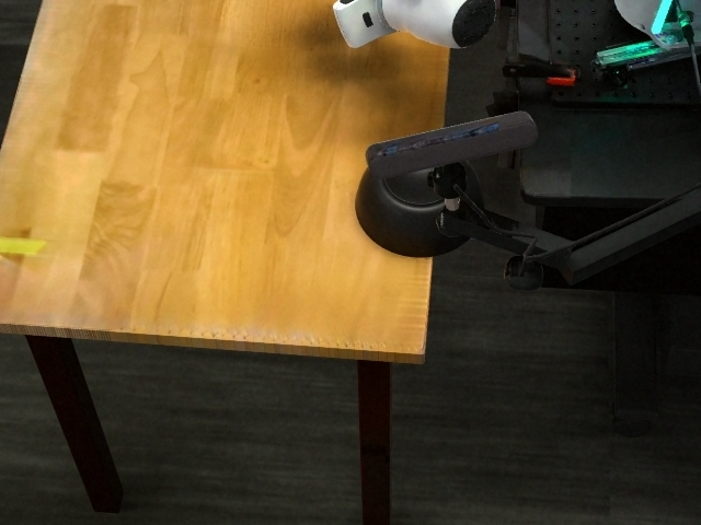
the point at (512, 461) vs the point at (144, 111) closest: point at (144, 111)
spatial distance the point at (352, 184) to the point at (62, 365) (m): 0.49
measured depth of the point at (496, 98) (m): 2.17
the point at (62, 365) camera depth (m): 2.15
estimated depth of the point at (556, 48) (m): 2.17
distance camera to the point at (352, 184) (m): 2.05
